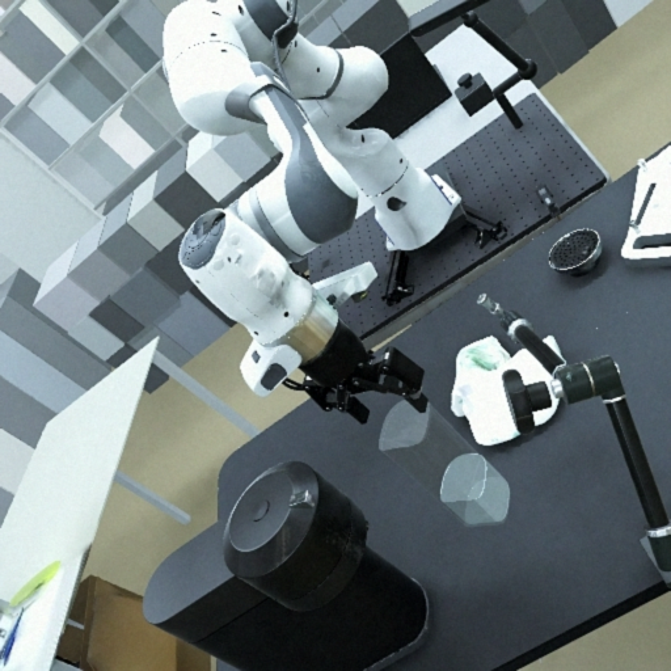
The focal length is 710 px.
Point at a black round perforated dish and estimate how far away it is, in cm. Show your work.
Location: (586, 243)
Endpoints: (558, 272), (597, 233)
Apparent span = sqrt((597 - 558)^2 + (272 - 233)^2) = 55 px
Actual span ≈ 9.1 cm
Depth = focal length * actual span / apparent span = 710 * 9.1 / 55 = 117.5 cm
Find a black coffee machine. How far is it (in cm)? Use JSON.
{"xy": [252, 613], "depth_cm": 86.7}
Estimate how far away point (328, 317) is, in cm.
78.4
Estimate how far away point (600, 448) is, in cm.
96.6
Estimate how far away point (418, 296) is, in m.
1.45
